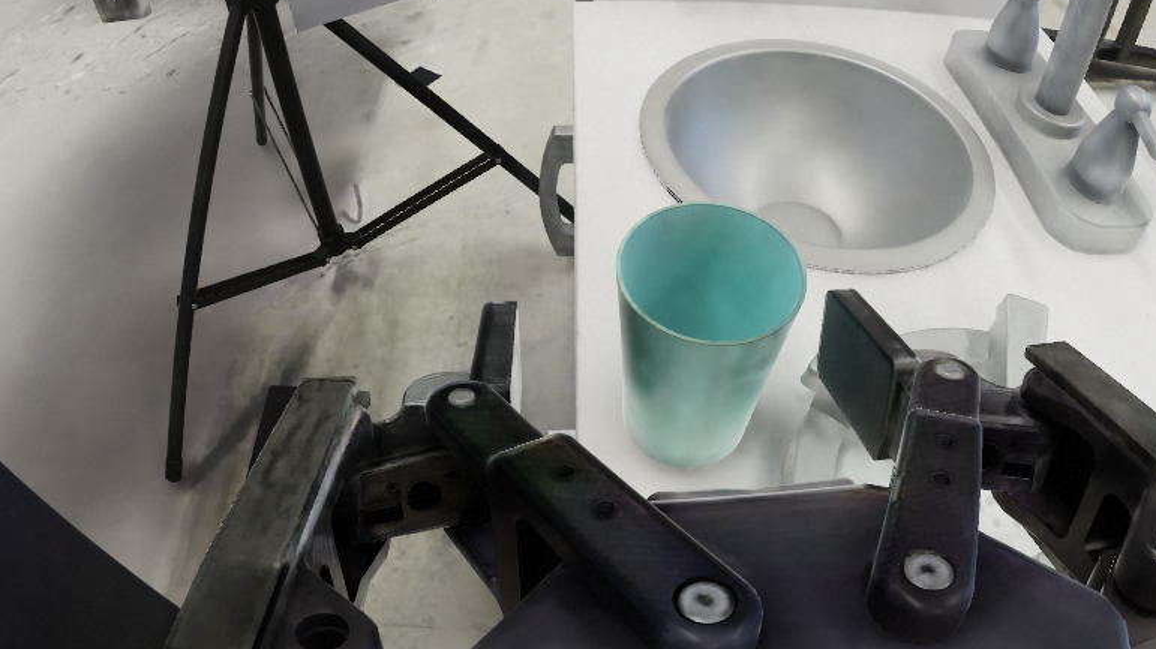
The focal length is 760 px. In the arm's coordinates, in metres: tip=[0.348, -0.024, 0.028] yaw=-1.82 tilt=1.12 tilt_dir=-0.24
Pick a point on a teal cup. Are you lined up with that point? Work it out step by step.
Teal cup: at (711, 328)
Spot straight below the gripper: (658, 386)
Error right in the picture ~ 0.022 m
Error up in the picture ~ 0.032 m
Picture right, in the arm's axes = (cos(yaw), sin(yaw)) = (cos(-1.82), sin(-1.82)) = (-0.247, -0.969)
Picture up, in the arm's axes = (-sin(yaw), cos(yaw)) = (0.969, -0.247)
Move = error right * picture right + error up * picture up = 0.022 * (-0.247, -0.969) + 0.032 * (0.969, -0.247) = (0.026, -0.029) m
Target = tip + move = (0.348, -0.024) + (0.026, -0.029) = (0.374, -0.053) m
Distance to move = sqrt(0.026**2 + (-0.029)**2) = 0.039 m
Lined up (within 0.02 m)? 0.039 >= 0.02, so no
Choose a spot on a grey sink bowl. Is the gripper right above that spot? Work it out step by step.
Grey sink bowl: at (753, 122)
Spot straight below the gripper: (658, 386)
Error right in the picture ~ 0.081 m
Error up in the picture ~ 0.209 m
Picture right, in the arm's axes = (cos(yaw), sin(yaw)) = (cos(-1.82), sin(-1.82)) = (-0.247, -0.969)
Picture up, in the arm's axes = (-sin(yaw), cos(yaw)) = (0.969, -0.247)
Move = error right * picture right + error up * picture up = 0.081 * (-0.247, -0.969) + 0.209 * (0.969, -0.247) = (0.183, -0.130) m
Target = tip + move = (0.348, -0.024) + (0.183, -0.130) = (0.531, -0.154) m
Distance to move = sqrt(0.183**2 + (-0.130)**2) = 0.224 m
Lined up (within 0.02 m)? 0.224 >= 0.02, so no
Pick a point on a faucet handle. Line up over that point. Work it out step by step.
Faucet handle: at (1021, 33)
Spot straight below the gripper: (658, 386)
Error right in the picture ~ 0.214 m
Error up in the picture ~ 0.193 m
Picture right, in the arm's axes = (cos(yaw), sin(yaw)) = (cos(-1.82), sin(-1.82)) = (-0.247, -0.969)
Picture up, in the arm's axes = (-sin(yaw), cos(yaw)) = (0.969, -0.247)
Move = error right * picture right + error up * picture up = 0.214 * (-0.247, -0.969) + 0.193 * (0.969, -0.247) = (0.134, -0.255) m
Target = tip + move = (0.348, -0.024) + (0.134, -0.255) = (0.482, -0.279) m
Distance to move = sqrt(0.134**2 + (-0.255)**2) = 0.288 m
Lined up already (within 0.02 m)? 0.288 >= 0.02, so no
